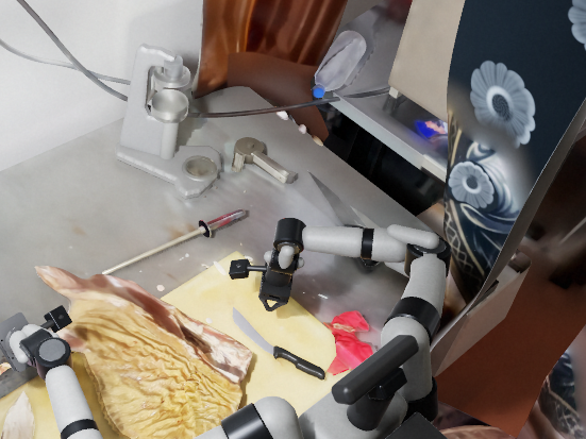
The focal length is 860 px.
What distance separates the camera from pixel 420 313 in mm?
1511

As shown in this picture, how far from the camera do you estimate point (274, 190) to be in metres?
2.40

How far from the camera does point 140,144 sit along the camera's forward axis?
92.46 inches

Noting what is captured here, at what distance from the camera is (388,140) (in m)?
2.43

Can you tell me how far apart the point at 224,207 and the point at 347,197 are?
362 millimetres

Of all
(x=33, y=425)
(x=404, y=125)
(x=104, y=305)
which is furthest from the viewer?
(x=404, y=125)

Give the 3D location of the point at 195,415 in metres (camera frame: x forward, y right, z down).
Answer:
(1.768, -0.204, 0.408)

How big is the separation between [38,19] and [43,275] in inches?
25.34

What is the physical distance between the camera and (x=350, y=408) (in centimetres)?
142.8

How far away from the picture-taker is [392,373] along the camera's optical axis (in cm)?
136.4

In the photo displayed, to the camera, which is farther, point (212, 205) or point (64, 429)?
point (212, 205)

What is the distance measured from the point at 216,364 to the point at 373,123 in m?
0.92

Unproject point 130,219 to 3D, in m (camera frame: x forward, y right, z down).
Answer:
(2.213, -0.425, 0.000)

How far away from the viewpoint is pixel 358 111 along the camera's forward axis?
246.3cm

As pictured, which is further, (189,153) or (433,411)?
(189,153)

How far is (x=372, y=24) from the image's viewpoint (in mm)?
2805

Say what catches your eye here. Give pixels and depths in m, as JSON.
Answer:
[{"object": "black handled curved knife", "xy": [304, 368], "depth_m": 1.938}, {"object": "grey clipping press", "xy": [161, 125], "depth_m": 2.289}]

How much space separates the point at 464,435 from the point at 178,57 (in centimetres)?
129.9
